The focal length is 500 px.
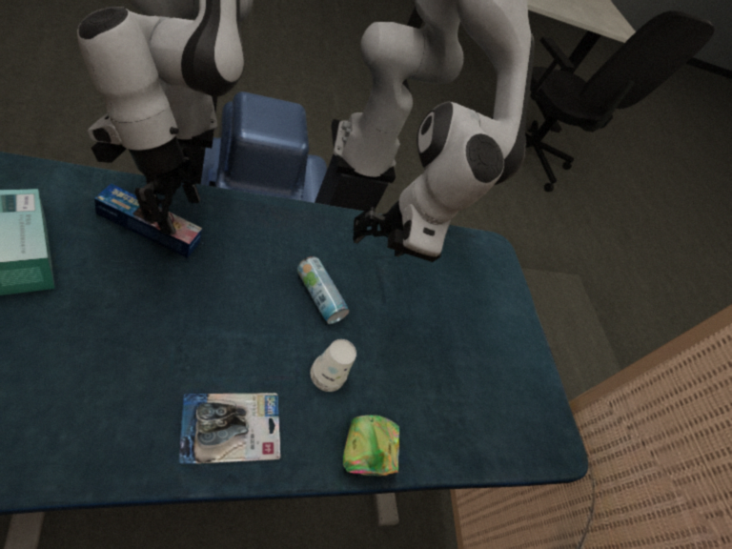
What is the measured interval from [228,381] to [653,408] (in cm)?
84.9

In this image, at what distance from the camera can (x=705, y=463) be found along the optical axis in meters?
0.908

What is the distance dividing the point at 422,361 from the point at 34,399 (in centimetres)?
72.5

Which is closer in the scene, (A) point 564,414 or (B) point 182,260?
(B) point 182,260

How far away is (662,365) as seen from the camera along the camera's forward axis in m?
1.015

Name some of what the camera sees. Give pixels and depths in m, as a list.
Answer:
- drink can (319, 294): 1.065 m

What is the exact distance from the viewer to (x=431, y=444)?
1001 mm

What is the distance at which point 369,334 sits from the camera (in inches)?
43.50

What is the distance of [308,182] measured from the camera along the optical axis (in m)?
1.839

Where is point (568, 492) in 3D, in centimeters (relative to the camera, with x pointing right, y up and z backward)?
(48.5, -52.1, -120.1)

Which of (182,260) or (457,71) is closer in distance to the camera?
(182,260)

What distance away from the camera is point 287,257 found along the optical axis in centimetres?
115.0

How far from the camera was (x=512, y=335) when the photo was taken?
1252 mm

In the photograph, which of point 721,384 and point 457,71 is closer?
point 721,384

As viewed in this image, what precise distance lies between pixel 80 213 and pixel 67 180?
9.4cm

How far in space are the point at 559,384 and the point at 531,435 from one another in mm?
176

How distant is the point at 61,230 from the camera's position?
3.265ft

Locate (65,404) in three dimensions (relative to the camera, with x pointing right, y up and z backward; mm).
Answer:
(-490, -212, -817)
